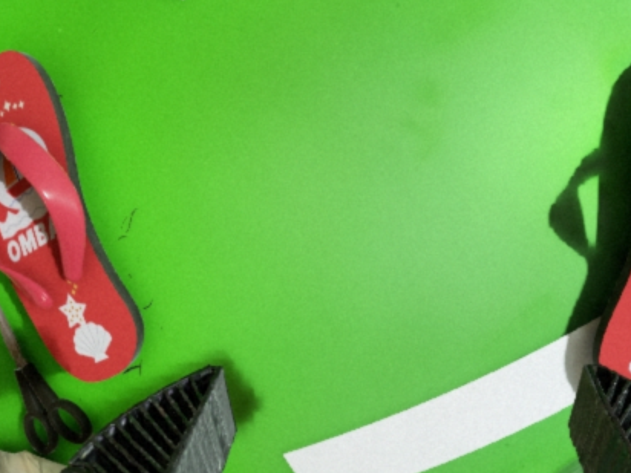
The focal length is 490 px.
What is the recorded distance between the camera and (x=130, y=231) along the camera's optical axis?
0.23 metres

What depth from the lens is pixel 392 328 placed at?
0.720ft

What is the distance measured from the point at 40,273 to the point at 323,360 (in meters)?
0.15

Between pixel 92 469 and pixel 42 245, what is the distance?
0.17 m

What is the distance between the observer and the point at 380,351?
222 millimetres

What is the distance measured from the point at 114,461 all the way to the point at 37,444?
0.22 metres

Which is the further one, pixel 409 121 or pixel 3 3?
pixel 3 3

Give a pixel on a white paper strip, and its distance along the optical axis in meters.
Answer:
(530, 386), 0.211 meters

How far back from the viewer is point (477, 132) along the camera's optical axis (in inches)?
8.03

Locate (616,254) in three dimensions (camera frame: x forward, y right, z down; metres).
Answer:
(0.199, 0.138, 0.012)

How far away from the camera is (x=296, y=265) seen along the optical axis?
223mm

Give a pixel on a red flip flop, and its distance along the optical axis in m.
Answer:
(39, 250), 0.227 m

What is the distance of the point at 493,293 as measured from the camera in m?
0.21

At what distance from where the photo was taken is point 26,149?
198 mm

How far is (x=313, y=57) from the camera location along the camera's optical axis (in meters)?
0.21

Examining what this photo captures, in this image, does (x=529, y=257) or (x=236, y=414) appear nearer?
(x=529, y=257)

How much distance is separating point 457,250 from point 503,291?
29 mm

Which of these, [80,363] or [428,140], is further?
[80,363]

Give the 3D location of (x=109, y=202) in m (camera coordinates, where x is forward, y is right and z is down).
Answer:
(0.236, -0.105, -0.014)
